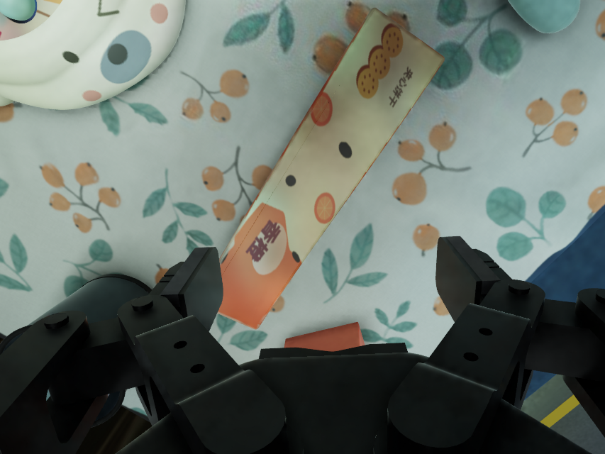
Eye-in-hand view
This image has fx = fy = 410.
Prompt: How far away from the viewer does the long orange food box @ x=336, y=152 sit? I need it in cm.
Response: 24.8

Prompt: Distance from the spot at pixel x=587, y=112 to the spot at pixel x=419, y=5? I need it in cm.
Response: 15.7

Prompt: quick check: the spot at pixel x=419, y=5 or the spot at pixel x=362, y=330 closer to cam?
Response: spot at pixel x=419, y=5

Prompt: Estimate the real-world distance between the long orange food box @ x=336, y=152 and the spot at pixel x=362, y=330. I need it in cm.
Response: 20.1

Prompt: what depth is the spot at pixel x=184, y=369 at
I need it in cm.
Response: 7.3

